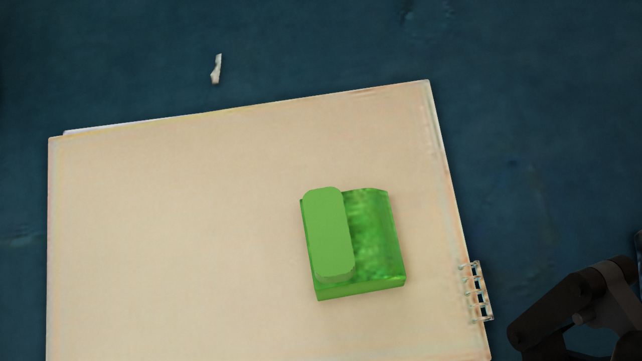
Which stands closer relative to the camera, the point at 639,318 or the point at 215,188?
the point at 639,318

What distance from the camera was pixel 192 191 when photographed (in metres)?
0.48

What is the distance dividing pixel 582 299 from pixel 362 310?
0.733ft

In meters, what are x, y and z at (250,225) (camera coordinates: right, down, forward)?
(-0.051, 0.033, 0.468)

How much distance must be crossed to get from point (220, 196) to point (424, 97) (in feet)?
0.57

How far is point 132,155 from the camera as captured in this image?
1.616 ft

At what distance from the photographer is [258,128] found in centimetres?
49.7

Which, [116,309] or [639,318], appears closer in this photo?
[639,318]

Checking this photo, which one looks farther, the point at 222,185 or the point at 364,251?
the point at 222,185

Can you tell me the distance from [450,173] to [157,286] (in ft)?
0.73

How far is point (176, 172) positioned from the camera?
1.594 feet

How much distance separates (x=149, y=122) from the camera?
503mm

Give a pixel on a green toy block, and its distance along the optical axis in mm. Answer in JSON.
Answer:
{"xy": [336, 249], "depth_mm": 400}

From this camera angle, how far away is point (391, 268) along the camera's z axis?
418 mm

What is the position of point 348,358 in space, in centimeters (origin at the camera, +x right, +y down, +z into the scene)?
(1.8, 11.8, 43.0)

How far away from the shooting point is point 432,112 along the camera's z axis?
49.6 cm

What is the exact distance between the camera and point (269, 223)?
468 mm

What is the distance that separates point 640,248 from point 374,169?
191 mm
